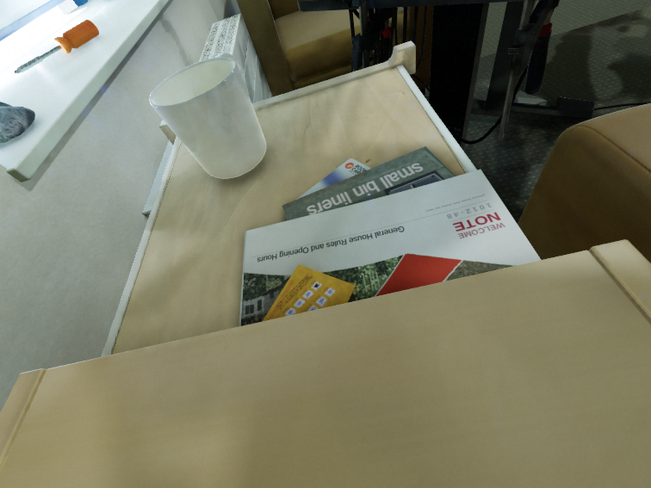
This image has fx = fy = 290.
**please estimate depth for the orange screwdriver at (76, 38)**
The z-distance from the camera to the orange screwdriver at (76, 38) is 61.1 centimetres.

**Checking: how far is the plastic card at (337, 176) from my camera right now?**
From the lens, the plastic card at (337, 176) is about 30.2 centimetres away.

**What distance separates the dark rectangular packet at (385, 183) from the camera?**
Measured from the camera, the dark rectangular packet at (385, 183) is 27.7 centimetres away.

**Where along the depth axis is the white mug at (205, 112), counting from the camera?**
The camera's distance to the white mug at (205, 112) comes out to 27.0 centimetres.

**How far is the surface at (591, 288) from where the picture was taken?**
In camera coordinates, the surface at (591, 288) has a depth of 15.2 centimetres.

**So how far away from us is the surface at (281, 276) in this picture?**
The z-distance from the camera to the surface at (281, 276) is 23.9 centimetres.

